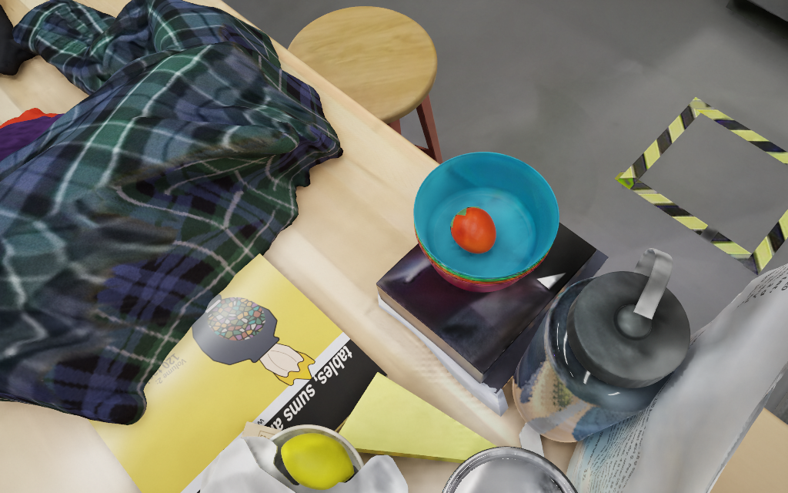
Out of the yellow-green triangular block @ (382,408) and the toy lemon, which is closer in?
The toy lemon.
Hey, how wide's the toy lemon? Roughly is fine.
4 cm.
